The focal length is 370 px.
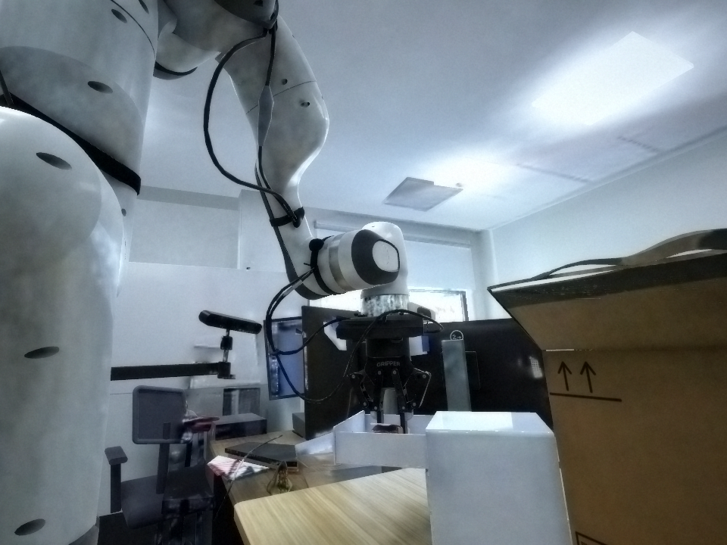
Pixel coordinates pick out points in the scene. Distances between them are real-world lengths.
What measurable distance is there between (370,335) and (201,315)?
449 millimetres

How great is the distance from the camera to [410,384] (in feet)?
4.426

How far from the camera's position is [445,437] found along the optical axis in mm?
504

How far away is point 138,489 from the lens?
1.666 metres

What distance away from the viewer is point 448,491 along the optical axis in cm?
49.0

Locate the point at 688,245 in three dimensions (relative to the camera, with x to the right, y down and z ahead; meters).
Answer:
(0.228, -0.019, 0.275)

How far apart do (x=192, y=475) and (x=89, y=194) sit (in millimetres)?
2040

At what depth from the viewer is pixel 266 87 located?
1.342 feet

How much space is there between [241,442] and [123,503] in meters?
0.624

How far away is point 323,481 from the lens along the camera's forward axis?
1026 millimetres

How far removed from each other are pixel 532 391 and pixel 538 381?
3.8 cm

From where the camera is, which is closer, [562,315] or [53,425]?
[53,425]

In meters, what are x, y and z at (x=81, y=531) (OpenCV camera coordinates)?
(-0.178, 0.164, 0.220)

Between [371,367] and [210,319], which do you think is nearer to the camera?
[371,367]

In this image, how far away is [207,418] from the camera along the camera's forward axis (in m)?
1.719

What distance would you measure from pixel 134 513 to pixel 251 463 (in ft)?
2.308

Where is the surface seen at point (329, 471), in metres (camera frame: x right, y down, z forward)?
(-0.109, 0.605, 1.111)

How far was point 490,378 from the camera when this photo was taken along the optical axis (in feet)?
4.003

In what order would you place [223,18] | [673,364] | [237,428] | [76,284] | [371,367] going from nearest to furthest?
1. [76,284]
2. [673,364]
3. [223,18]
4. [371,367]
5. [237,428]

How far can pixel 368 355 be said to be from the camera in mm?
620

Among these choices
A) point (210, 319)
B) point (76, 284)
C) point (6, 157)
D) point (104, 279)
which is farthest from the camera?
point (210, 319)

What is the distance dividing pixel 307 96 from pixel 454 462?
0.517 metres

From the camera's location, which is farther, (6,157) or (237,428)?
(237,428)
